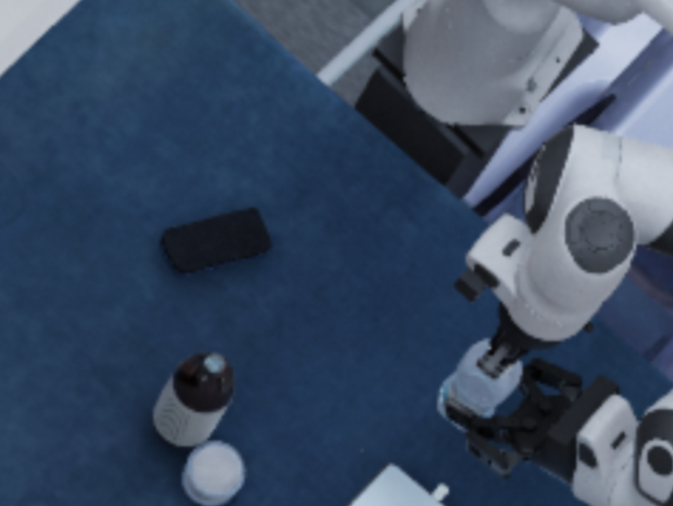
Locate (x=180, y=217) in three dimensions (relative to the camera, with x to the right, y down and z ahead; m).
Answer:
(-0.169, -0.038, 3.741)

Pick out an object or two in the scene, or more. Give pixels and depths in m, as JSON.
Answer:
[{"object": "bottle", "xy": [188, 422], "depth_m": 3.557}, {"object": "black eraser", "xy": [242, 225], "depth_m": 3.728}]

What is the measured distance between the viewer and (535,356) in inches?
148.68

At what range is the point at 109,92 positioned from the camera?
12.391 feet

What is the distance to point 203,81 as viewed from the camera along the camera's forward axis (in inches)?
149.91

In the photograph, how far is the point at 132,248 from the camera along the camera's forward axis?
3.71 m

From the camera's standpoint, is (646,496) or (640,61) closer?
(646,496)

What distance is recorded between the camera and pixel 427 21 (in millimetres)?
3803

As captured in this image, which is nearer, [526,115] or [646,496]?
[646,496]

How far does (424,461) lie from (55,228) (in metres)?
0.47

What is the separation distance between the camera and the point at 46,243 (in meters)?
3.69

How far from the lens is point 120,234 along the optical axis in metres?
3.72

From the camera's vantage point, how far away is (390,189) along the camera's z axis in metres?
3.81

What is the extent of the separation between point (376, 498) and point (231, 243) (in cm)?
34.2

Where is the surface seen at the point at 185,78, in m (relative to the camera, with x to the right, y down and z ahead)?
(-0.165, -0.192, 3.804)

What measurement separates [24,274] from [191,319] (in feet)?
0.60

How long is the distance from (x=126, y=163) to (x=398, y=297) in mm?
329

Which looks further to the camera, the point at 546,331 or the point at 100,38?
the point at 100,38
